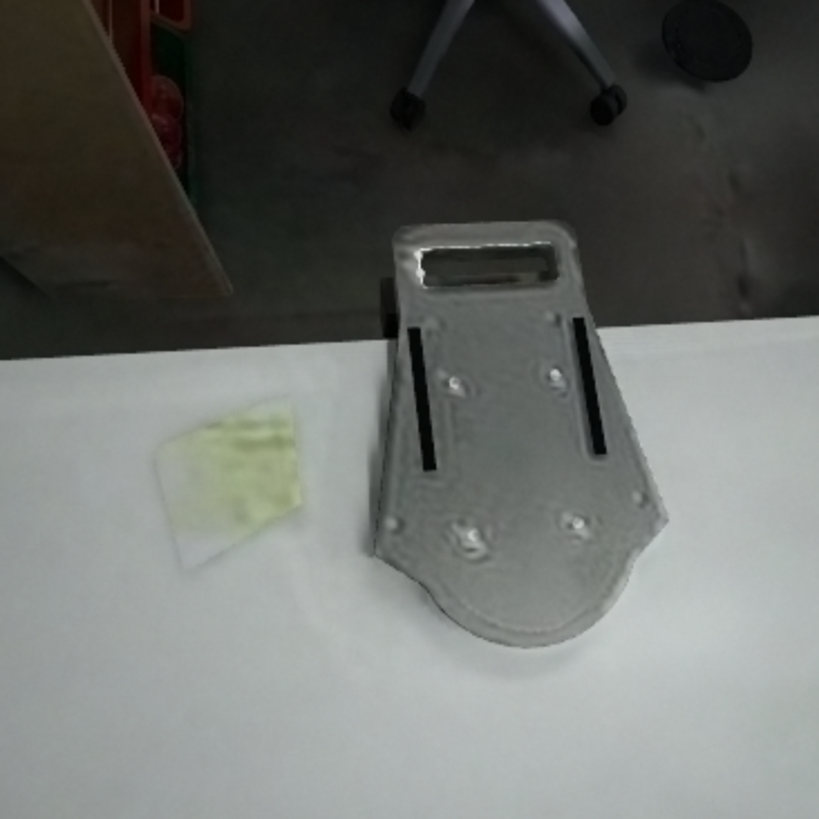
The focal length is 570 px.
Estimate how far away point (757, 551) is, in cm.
39.7
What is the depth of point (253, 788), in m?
0.333
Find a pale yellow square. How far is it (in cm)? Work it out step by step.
Position in the image: (209, 482)
Endpoints: (168, 511), (297, 457)
Size in pixels = √((297 − 168)² + (511 − 457)²) = 140 px
True size ≈ 8.4 cm
Distance = focal length × true size / size in pixels = 570 × 8.4 / 140 = 34.2 cm
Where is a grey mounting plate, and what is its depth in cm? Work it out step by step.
Position in the image: (547, 421)
Endpoints: (521, 222), (521, 646)
Size in pixels = 646 − 222 = 424 px
True size ≈ 28.1 cm
Distance = focal length × true size / size in pixels = 570 × 28.1 / 424 = 37.8 cm
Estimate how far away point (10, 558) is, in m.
0.339
